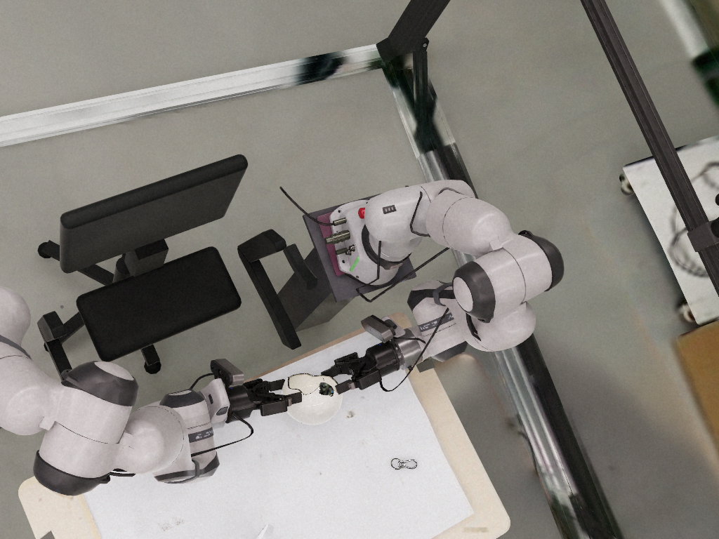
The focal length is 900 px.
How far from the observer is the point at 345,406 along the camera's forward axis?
2140 millimetres

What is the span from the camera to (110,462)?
1440mm

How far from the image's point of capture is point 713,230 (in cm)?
211.1

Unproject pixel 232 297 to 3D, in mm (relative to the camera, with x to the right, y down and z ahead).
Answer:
(-343, 75, 2416)

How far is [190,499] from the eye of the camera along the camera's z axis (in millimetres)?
1969

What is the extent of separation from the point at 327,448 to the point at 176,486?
355 millimetres

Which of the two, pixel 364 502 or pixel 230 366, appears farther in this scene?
pixel 364 502

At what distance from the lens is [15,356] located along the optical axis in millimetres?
1444

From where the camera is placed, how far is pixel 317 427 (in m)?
2.104

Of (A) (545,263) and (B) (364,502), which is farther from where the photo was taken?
(B) (364,502)

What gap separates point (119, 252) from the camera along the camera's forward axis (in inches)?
86.55

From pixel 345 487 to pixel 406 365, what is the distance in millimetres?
316

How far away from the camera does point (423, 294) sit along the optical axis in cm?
200.2

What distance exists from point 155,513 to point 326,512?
1.258ft

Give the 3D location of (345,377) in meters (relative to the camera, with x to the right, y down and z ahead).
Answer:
(-0.035, 0.259, 2.162)

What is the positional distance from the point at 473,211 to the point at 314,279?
571 millimetres

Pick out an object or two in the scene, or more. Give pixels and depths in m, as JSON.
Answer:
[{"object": "white eggshell shaped bowl", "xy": [327, 399], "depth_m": 1.992}]
